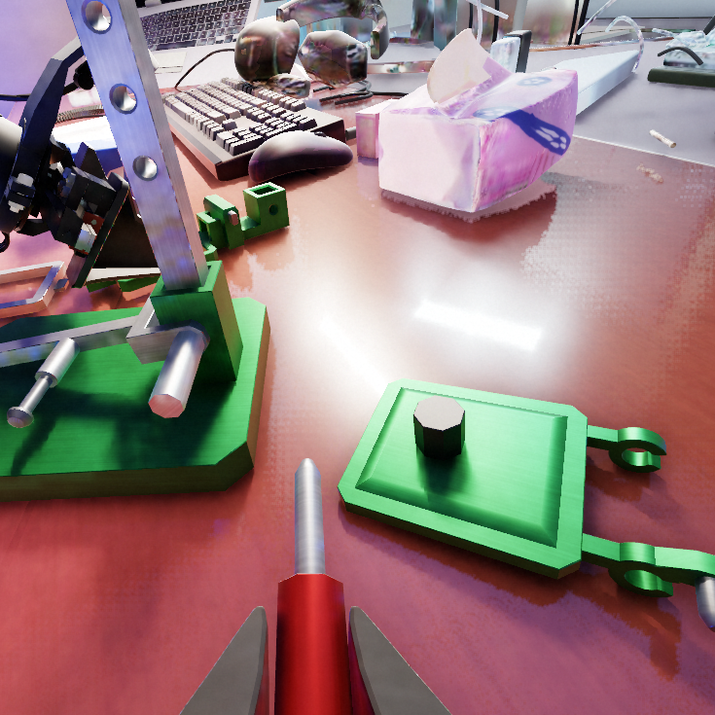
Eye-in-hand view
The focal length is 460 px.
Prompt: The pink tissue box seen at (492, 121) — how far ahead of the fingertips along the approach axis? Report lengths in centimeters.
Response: roughly 24.3cm

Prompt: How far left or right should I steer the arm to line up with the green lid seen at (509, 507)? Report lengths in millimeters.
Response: 62mm right

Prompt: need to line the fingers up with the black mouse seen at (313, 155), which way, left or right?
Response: right

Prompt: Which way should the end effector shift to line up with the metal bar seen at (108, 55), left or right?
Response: left

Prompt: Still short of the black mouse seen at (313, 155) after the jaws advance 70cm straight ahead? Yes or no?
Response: no

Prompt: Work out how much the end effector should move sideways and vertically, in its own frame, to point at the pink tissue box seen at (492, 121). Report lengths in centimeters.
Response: 12.6cm right and 16.4cm up

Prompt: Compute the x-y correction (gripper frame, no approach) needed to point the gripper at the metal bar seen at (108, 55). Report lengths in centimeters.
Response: 5.5cm left and 12.5cm up

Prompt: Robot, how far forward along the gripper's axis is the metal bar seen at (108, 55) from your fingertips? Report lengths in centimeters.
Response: roughly 6.3cm

